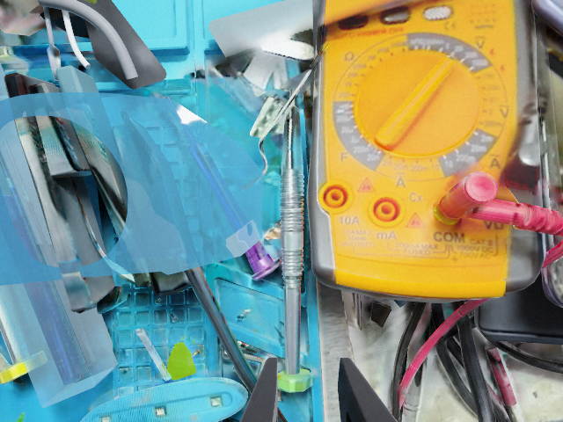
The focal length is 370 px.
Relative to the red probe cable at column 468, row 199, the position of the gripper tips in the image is lower.
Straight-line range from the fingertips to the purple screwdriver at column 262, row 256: 6 cm.
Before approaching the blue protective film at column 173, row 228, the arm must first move 5 cm left and 3 cm up.
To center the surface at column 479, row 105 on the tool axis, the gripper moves 6 cm right and 7 cm up.
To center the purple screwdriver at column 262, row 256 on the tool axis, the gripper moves 2 cm left and 1 cm up.
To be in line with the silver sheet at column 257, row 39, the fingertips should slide 2 cm left.
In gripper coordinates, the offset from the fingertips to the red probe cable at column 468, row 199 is 4 cm right, 6 cm up and 1 cm forward.
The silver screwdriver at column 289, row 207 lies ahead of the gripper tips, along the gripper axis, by 6 cm.
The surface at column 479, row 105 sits 11 cm from the gripper's fingertips.
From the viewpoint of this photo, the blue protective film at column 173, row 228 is 14 cm away.
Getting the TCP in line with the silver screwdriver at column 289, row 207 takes 0 cm left and 3 cm up.
